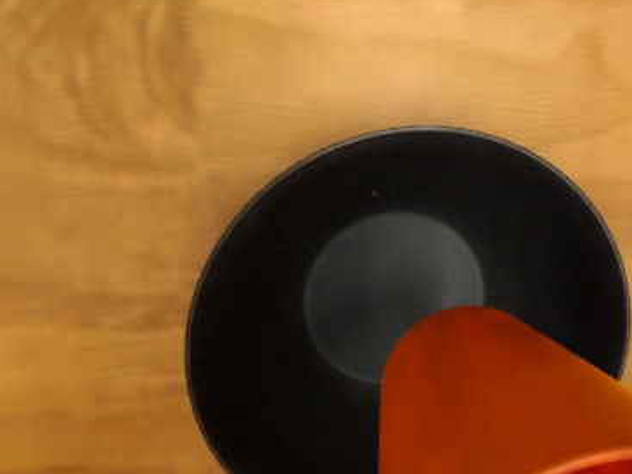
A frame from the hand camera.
Which one is closer to the lens, the point at (459, 151) or the point at (374, 269), in this image? Answer in a sentence. -> In the depth comparison of the point at (459, 151) and the point at (374, 269), the closer one is the point at (459, 151).
Is the point at (265, 89) more distant from the camera than 10 cm? True or false? -> true
I'd like to know the distance between the point at (331, 409) and the point at (567, 135). Answer in a sentence. -> As the crow flies, the point at (331, 409) to the point at (567, 135) is 18.3 cm.
Less than 40 cm between the lens and the point at (567, 135)? True or false? -> true
